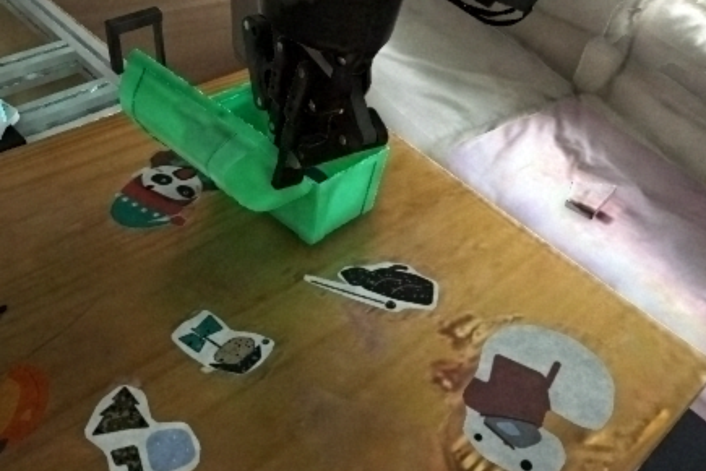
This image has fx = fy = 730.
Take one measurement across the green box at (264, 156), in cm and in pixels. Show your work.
True size: about 20.5 cm
Endpoints: (118, 89), (372, 206)
Apparent size = sqrt((372 - 118)^2 + (206 - 89)^2) = 280 px
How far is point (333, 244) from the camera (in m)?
0.557
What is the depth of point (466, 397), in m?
0.464
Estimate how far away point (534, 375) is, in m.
0.483
